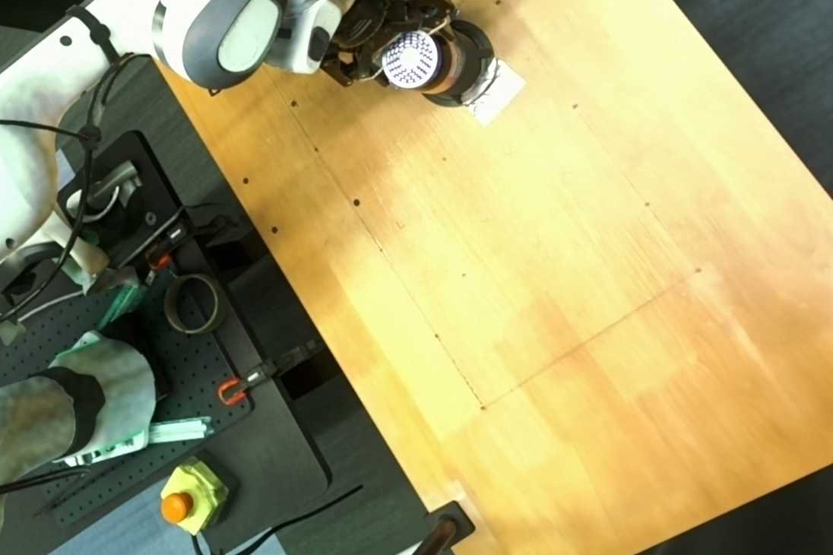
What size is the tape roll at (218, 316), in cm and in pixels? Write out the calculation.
Physical size ≈ 9.0 cm
Edges: (164, 299), (227, 307)
Size in pixels = √((227 − 164)² + (307 − 299)²) = 64 px
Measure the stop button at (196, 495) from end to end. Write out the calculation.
Physical size ≈ 10.6 cm
Edges: (170, 522), (225, 467)
Size in pixels = √((225 − 170)² + (522 − 467)²) = 78 px
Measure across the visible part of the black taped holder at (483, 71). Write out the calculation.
Physical size ≈ 9.8 cm
Edges: (436, 104), (491, 44)
Size in pixels = √((491 − 436)² + (104 − 44)²) = 81 px
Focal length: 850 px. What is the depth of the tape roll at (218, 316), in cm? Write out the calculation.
Distance from the camera = focal length × physical size ÷ size in pixels = 850 × 9.0 ÷ 64 = 119.5 cm
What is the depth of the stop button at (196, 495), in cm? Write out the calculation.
Distance from the camera = focal length × physical size ÷ size in pixels = 850 × 10.6 ÷ 78 = 115.5 cm
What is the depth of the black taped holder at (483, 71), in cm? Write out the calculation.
Distance from the camera = focal length × physical size ÷ size in pixels = 850 × 9.8 ÷ 81 = 102.8 cm
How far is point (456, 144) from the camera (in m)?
1.029
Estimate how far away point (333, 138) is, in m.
1.106
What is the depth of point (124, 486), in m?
1.310
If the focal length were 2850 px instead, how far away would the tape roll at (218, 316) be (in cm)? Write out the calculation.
Distance from the camera = focal length × physical size ÷ size in pixels = 2850 × 9.0 ÷ 64 = 400.8 cm
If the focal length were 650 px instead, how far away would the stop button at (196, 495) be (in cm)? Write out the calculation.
Distance from the camera = focal length × physical size ÷ size in pixels = 650 × 10.6 ÷ 78 = 88.3 cm
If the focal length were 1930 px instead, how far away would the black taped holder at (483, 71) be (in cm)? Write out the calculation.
Distance from the camera = focal length × physical size ÷ size in pixels = 1930 × 9.8 ÷ 81 = 233.5 cm
